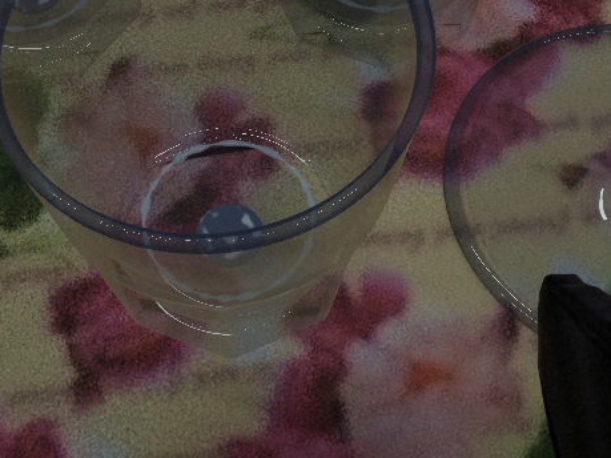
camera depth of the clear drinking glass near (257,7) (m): 0.193
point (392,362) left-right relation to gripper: right
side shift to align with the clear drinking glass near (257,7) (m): 0.007 to the right
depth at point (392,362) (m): 0.206
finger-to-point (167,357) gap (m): 0.073
